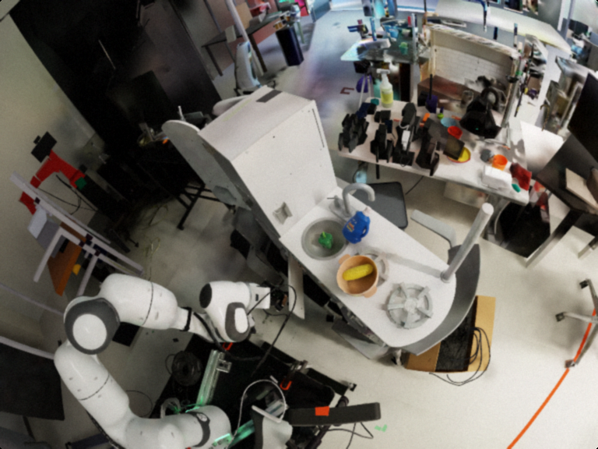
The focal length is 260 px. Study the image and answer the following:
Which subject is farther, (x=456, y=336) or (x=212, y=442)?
(x=456, y=336)

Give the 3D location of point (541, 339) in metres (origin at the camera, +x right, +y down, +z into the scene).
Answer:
(1.584, 0.750, 1.017)

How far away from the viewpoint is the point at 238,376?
78.8cm

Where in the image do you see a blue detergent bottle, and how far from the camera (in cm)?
(353, 236), 77.9 cm

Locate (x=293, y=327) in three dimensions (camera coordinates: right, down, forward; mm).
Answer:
(-38, 670, 1590)

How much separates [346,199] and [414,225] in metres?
1.145

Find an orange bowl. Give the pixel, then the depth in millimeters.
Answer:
(345, 261), 723 millimeters

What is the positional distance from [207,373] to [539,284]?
2.050m

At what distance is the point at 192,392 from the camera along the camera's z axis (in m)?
0.801

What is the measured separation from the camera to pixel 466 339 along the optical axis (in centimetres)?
100.5

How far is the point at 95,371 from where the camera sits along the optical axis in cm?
34.9

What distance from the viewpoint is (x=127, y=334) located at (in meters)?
1.771

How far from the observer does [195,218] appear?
2.344m

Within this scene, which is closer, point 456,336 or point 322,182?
point 322,182

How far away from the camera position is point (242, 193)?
3.302 feet

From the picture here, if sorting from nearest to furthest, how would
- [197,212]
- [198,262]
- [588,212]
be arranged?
[588,212]
[198,262]
[197,212]

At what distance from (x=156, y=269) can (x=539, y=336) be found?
315.6cm

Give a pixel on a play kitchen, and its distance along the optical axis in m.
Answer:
(287,146), 0.689 m

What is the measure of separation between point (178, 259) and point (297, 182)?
1.786 meters

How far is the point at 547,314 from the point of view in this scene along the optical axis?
1.073 meters
